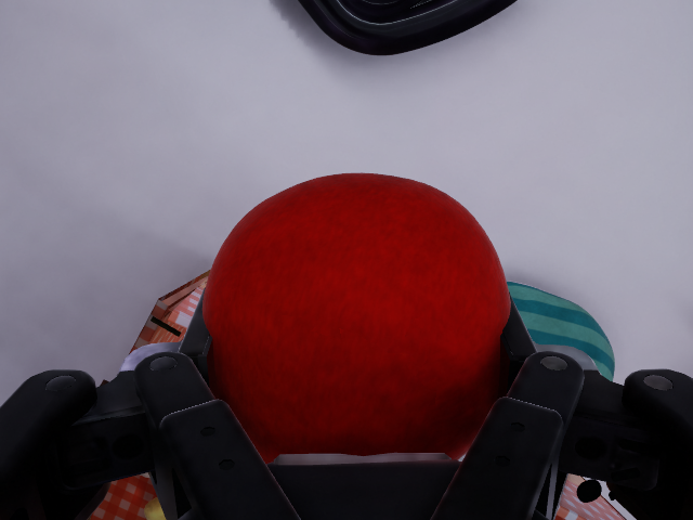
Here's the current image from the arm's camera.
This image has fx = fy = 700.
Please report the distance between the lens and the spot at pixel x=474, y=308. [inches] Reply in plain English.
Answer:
The spot at pixel x=474, y=308 lies at roughly 6 in from the camera.
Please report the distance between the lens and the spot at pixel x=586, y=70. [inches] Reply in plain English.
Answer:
The spot at pixel x=586, y=70 lies at roughly 13 in from the camera.
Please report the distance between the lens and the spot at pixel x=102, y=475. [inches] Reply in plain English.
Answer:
The spot at pixel x=102, y=475 lies at roughly 5 in from the camera.
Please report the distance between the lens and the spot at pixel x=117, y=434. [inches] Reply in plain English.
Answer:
The spot at pixel x=117, y=434 lies at roughly 5 in from the camera.
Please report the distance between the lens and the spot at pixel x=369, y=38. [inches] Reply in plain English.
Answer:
The spot at pixel x=369, y=38 lies at roughly 11 in from the camera.
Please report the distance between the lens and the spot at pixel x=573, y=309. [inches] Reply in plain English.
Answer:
The spot at pixel x=573, y=309 lies at roughly 14 in from the camera.
